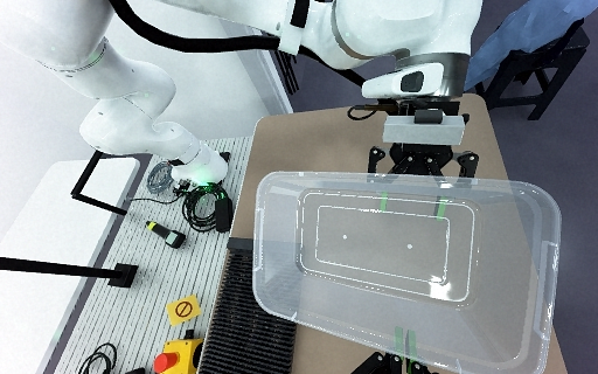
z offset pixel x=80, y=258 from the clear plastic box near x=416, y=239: 0.504 meters.
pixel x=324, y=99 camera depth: 1.932 meters.
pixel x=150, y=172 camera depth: 0.961 meters.
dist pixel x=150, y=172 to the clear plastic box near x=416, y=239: 1.025 meters.
